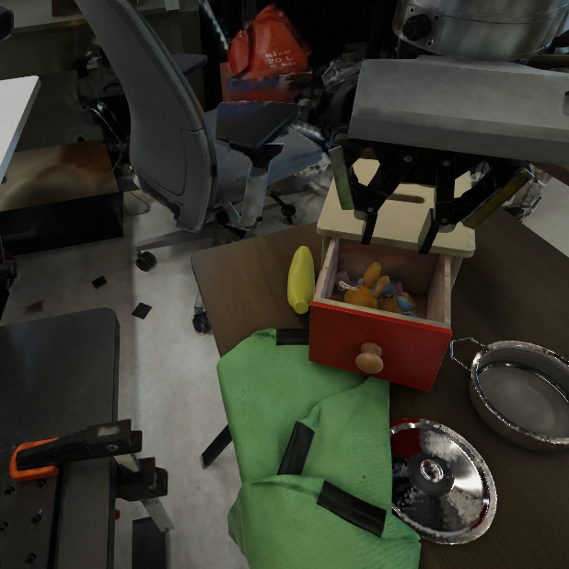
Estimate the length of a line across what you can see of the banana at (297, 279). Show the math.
Physical span ≈ 3.2 cm
Opposite edges: (288, 279), (314, 279)
Span in the image = 314 − 288 = 26 px
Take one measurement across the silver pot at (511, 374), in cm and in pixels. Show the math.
Physical span ≈ 9.5 cm
Opposite edges: (513, 340), (513, 442)
Span in the image = 442 − 340 = 102 px
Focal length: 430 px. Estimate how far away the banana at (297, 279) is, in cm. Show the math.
Depth = focal length × physical span ÷ span in the image = 430 × 3.2 ÷ 26 = 52.9 cm
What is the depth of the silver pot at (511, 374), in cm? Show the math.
Depth = focal length × physical span ÷ span in the image = 430 × 9.5 ÷ 102 = 40.0 cm
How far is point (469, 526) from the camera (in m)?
0.327
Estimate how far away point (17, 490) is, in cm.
34.4
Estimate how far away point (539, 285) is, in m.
0.500
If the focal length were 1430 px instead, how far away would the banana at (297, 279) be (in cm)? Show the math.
Depth = focal length × physical span ÷ span in the image = 1430 × 3.2 ÷ 26 = 176.0 cm
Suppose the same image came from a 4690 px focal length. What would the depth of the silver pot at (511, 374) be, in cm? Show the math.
Depth = focal length × physical span ÷ span in the image = 4690 × 9.5 ÷ 102 = 436.8 cm
